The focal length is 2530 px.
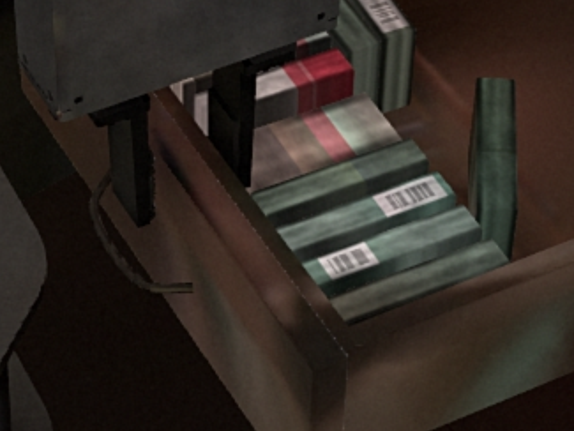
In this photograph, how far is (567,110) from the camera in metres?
1.346

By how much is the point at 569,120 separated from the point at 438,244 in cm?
17.3

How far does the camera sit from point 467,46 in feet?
4.524

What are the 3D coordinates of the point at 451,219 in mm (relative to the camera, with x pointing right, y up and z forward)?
(79, -2, 1211)

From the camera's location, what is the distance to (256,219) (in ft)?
3.896

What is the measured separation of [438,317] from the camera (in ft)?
3.774

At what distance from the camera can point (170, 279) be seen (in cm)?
125.3

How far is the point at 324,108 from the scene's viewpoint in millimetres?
1266

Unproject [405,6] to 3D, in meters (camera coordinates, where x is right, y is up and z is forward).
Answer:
(0.065, 0.116, 1.401)

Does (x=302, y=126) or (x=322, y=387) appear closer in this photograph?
(x=322, y=387)

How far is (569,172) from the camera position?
1313mm

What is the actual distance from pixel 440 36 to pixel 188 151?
0.230 meters

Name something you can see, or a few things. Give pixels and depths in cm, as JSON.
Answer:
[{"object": "beige packet", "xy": [301, 133], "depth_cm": 125.3}, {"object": "slim green box", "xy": [490, 191], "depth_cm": 122.5}, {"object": "green packet", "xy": [392, 43], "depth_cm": 130.6}]

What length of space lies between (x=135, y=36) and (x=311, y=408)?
7.26 inches

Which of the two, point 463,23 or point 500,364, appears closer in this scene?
point 500,364

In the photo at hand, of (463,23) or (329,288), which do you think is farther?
(463,23)

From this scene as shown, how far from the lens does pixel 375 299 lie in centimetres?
117.3

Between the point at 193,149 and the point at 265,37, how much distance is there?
86mm
